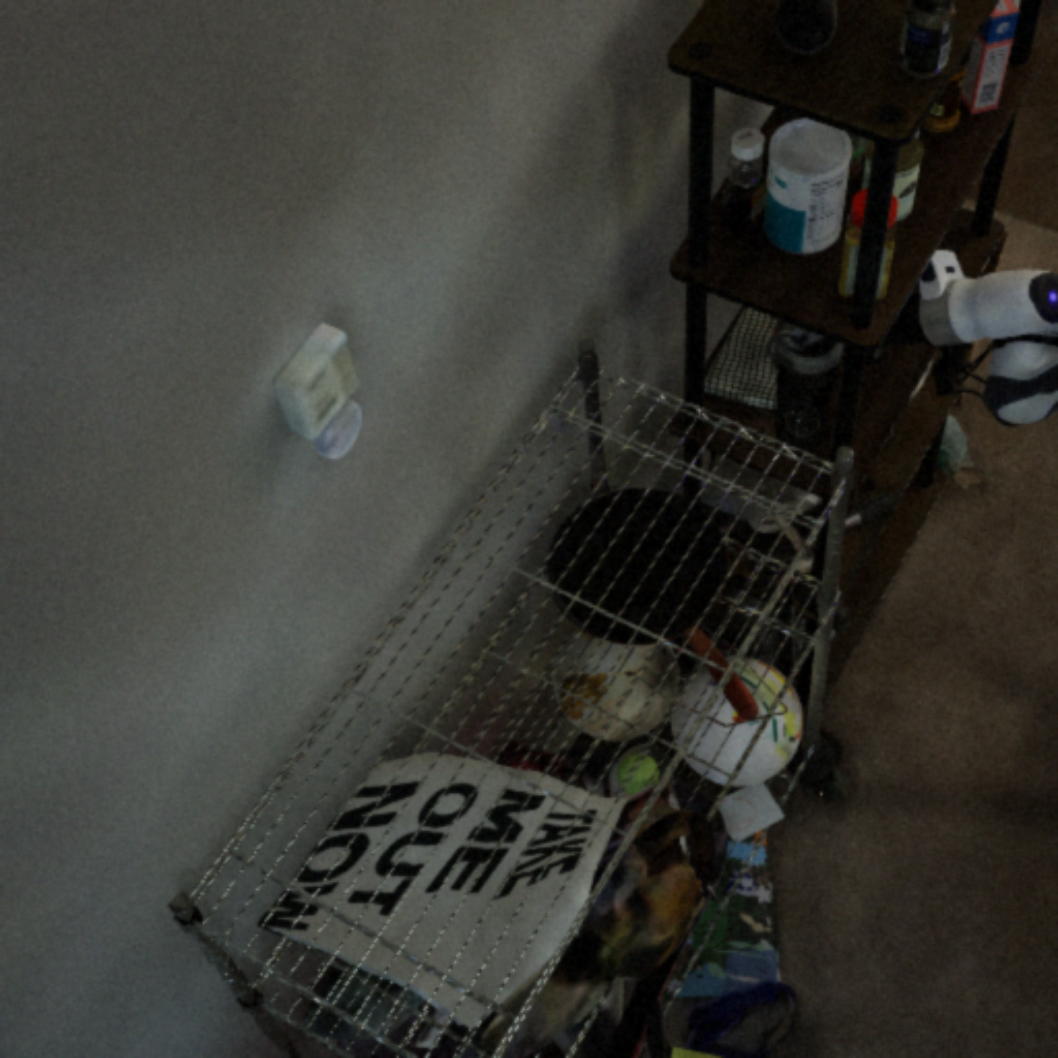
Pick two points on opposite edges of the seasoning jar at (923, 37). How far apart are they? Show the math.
Physical span ≈ 5.0 cm
Opposite edges: (903, 34), (950, 41)
Span in the image = sqrt((950 - 903)^2 + (41 - 34)^2) = 48 px
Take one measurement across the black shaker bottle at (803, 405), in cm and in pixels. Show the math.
Physical span ≈ 7.1 cm
Opposite edges: (777, 404), (828, 407)
Span in the image = sqrt((828 - 777)^2 + (407 - 404)^2) = 51 px
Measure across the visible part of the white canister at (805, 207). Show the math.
Physical span ≈ 9.9 cm
Opposite edges: (764, 203), (842, 212)
Span in the image = sqrt((842 - 764)^2 + (212 - 203)^2) = 79 px
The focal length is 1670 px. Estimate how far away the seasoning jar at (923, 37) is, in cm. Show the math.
Distance from the camera = focal length * physical span / span in the image = 1670 * 5.0 / 48 = 174.0 cm
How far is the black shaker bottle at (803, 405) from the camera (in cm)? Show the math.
Distance from the camera = focal length * physical span / span in the image = 1670 * 7.1 / 51 = 232.5 cm
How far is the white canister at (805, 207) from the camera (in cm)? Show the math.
Distance from the camera = focal length * physical span / span in the image = 1670 * 9.9 / 79 = 209.3 cm
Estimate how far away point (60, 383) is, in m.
1.36
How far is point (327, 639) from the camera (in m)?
1.98
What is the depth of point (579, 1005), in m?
2.05
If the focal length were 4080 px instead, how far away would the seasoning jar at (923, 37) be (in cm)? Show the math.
Distance from the camera = focal length * physical span / span in the image = 4080 * 5.0 / 48 = 425.0 cm
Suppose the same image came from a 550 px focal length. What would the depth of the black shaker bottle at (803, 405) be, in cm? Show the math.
Distance from the camera = focal length * physical span / span in the image = 550 * 7.1 / 51 = 76.6 cm
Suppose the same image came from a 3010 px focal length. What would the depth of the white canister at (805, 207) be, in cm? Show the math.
Distance from the camera = focal length * physical span / span in the image = 3010 * 9.9 / 79 = 377.2 cm
